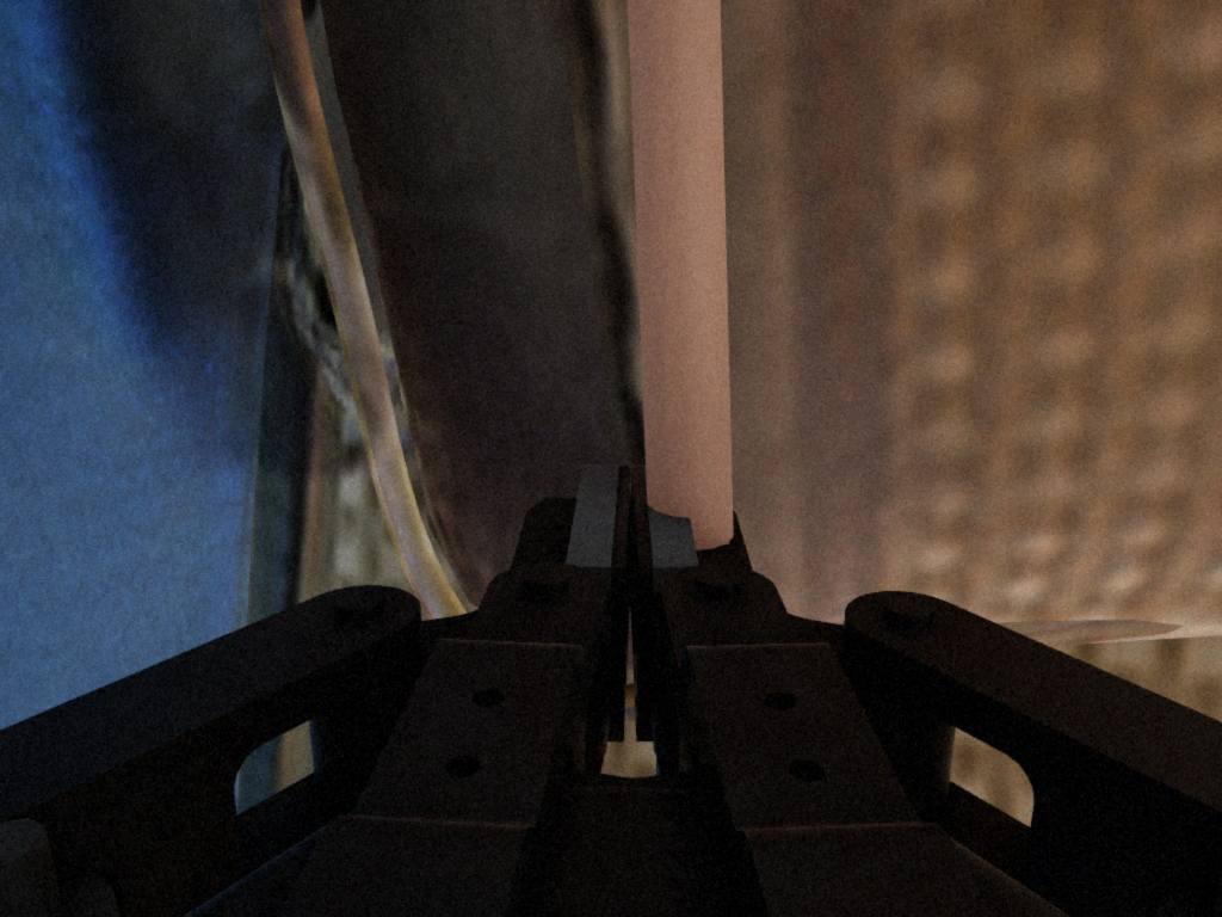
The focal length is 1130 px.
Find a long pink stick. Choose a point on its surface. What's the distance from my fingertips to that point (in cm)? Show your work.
Where the fingertips would meet: pixel (630, 549), depth: about 15.5 cm
Long pink stick: pixel (691, 377), depth: about 13.3 cm
Ahead = object depth - fingertip depth = 13.3 - 15.5 = -2.2 cm
Right of the fingertips: about 0.7 cm
Down from the fingertips: about -2.2 cm
Distance = sqrt(ahead^2 + right^2 + down^2) = sqrt((-2.2)^2 + 0.7^2 + (-2.2)^2) = 3.2 cm
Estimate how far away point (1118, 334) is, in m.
0.15
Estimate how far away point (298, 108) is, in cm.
18.9
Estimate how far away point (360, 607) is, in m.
0.11
